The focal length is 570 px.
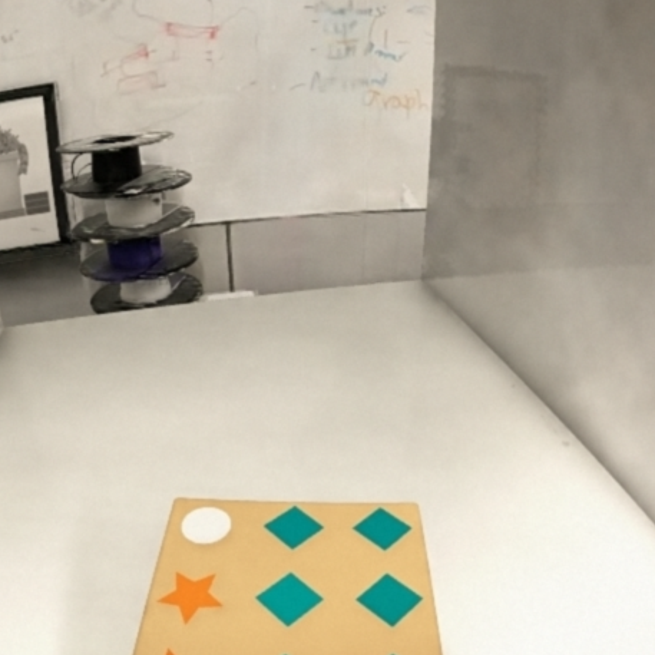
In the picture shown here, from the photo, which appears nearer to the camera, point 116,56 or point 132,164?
point 132,164

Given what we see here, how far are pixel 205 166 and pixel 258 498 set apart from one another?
99.0 cm

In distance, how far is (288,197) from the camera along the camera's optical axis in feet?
3.814

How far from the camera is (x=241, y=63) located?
3.324ft

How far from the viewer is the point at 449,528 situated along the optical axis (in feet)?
0.625

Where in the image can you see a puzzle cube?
[311,614]

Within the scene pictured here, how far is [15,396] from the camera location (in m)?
0.261

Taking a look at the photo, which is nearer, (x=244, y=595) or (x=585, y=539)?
(x=244, y=595)

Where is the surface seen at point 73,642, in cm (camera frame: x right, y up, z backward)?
(-7.8, -9.5, -14.2)

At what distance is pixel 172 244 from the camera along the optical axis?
3.247 feet

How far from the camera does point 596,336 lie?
0.710 feet

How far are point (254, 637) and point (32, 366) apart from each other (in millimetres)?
250

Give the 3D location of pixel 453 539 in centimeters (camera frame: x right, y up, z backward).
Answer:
(4.4, -7.4, -18.6)

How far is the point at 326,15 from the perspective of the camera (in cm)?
100.5

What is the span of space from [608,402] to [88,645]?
0.692 feet

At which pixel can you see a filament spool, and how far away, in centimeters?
[146,260], 89.7 centimeters

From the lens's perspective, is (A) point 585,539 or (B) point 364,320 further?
(B) point 364,320

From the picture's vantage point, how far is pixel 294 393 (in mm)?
268

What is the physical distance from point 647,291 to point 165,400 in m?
0.214
